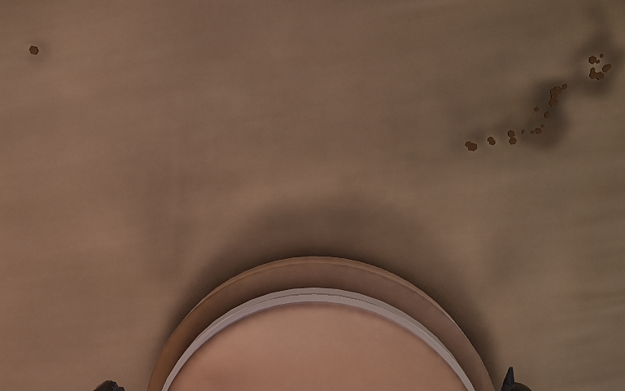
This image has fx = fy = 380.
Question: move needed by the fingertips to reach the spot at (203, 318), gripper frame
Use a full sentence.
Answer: The arm brings its fingertips to the spot at (203, 318) by translating the gripper 31mm to the left, 8mm up and 18mm forward.

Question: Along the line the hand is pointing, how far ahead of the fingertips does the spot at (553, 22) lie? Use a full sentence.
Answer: Only counting the approach direction, the spot at (553, 22) is forward of the fingertip plane by 55mm.

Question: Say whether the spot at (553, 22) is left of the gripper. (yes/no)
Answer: no

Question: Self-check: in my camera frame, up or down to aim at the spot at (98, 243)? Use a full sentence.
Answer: As shown by the wrist cam, the gripper reaches the spot at (98, 243) in aim by moving up.

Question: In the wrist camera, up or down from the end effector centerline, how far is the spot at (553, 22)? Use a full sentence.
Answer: The up/down offset of the spot at (553, 22) from the tool axis, in the gripper's own frame, is 82mm up.

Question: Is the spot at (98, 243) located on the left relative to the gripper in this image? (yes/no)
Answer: yes

